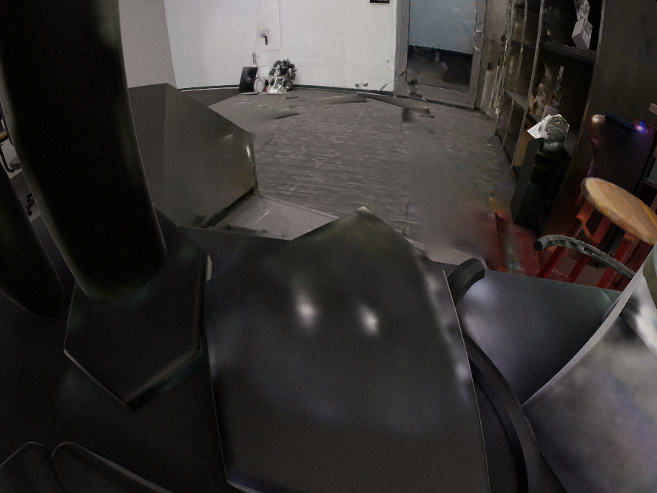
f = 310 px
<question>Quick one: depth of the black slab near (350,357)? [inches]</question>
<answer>2.3 in</answer>
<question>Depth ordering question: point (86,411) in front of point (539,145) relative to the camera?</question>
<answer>yes</answer>
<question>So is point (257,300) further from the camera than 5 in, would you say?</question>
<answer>no</answer>
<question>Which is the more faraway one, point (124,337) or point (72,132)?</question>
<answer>point (124,337)</answer>
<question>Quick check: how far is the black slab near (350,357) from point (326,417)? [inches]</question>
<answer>0.5 in</answer>
